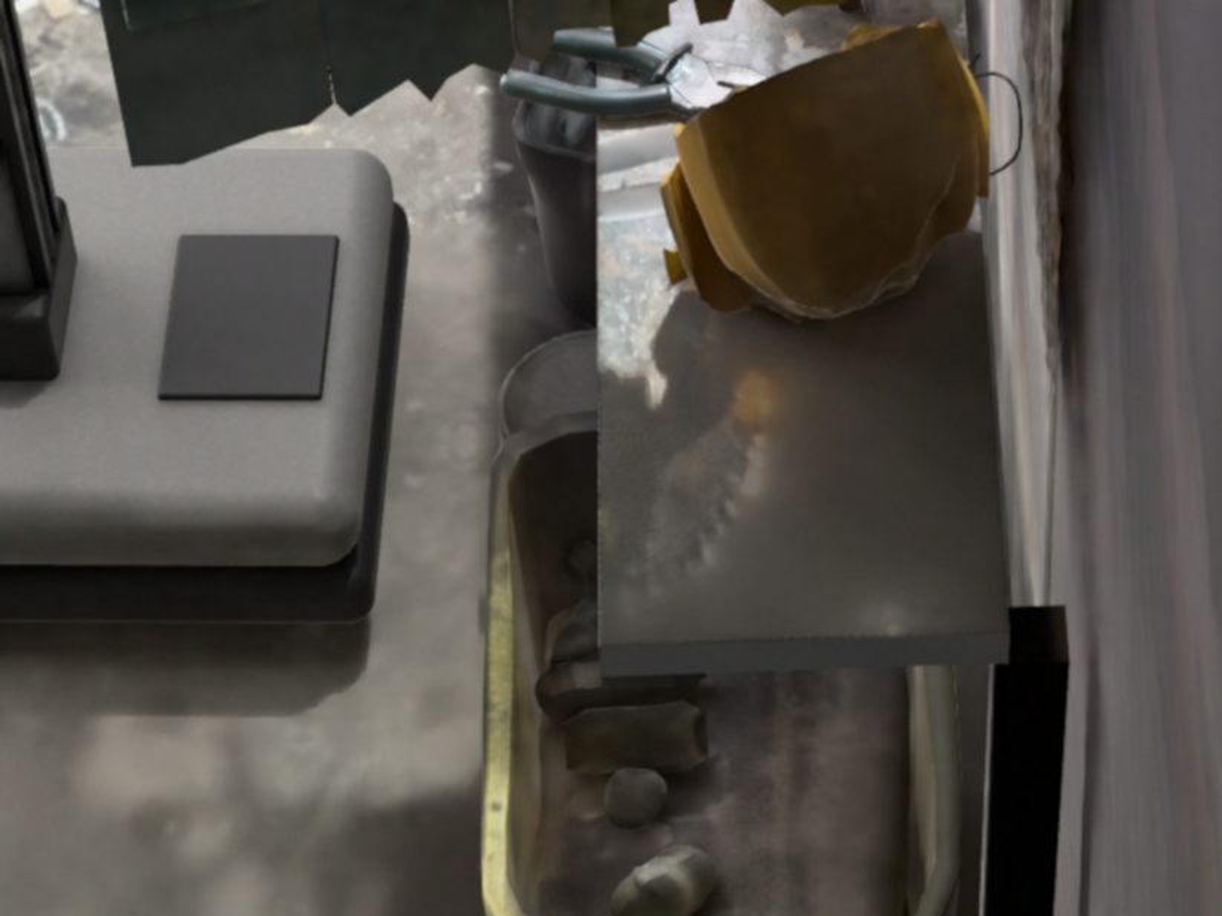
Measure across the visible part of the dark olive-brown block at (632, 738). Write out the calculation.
Real size ≈ 12.3 cm
Edge pixels: (564, 743), (706, 734)
Apparent size = √((706 − 564)² + (743 − 734)²) = 142 px
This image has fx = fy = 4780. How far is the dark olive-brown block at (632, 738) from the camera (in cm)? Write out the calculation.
Depth = focal length × real size / apparent size = 4780 × 12.3 / 142 = 414.0 cm
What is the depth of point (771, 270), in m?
3.252
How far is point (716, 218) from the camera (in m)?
3.265
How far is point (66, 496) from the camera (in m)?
4.250
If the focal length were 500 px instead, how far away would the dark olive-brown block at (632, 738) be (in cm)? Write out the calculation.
Depth = focal length × real size / apparent size = 500 × 12.3 / 142 = 43.3 cm
